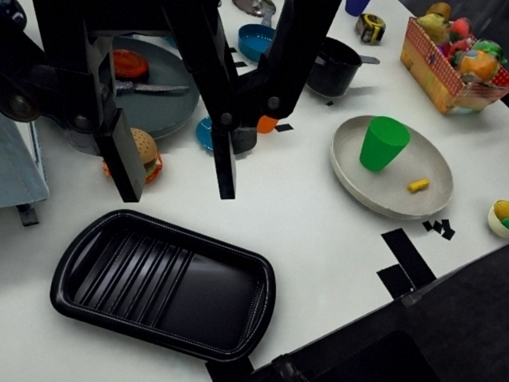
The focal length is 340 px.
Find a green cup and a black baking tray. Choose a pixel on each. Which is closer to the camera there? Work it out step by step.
Green cup: pixel (392, 133), depth ≈ 64.9 cm
Black baking tray: pixel (102, 269), depth ≈ 43.3 cm
Depths: 43.3 < 64.9
Answer: black baking tray
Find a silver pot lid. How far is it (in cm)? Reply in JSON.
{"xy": [257, 4], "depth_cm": 86.4}
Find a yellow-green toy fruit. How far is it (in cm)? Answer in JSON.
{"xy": [435, 32], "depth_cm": 85.9}
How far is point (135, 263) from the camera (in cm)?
44.9
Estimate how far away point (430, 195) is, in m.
0.671
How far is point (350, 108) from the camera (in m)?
0.763
